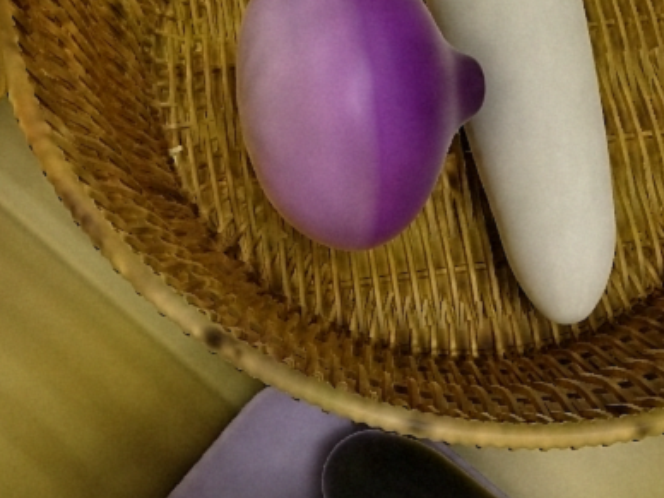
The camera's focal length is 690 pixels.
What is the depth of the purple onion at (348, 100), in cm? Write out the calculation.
Physical span ~ 6.2 cm
Edges: (249, 1), (434, 186)
Span in the image = sqrt((434 - 249)**2 + (186 - 1)**2) = 262 px
Depth = focal length * physical span / span in the image = 690 * 6.2 / 262 = 16.3 cm
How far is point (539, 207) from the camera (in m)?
0.189
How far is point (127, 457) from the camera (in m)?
0.231
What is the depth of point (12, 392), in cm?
23.3
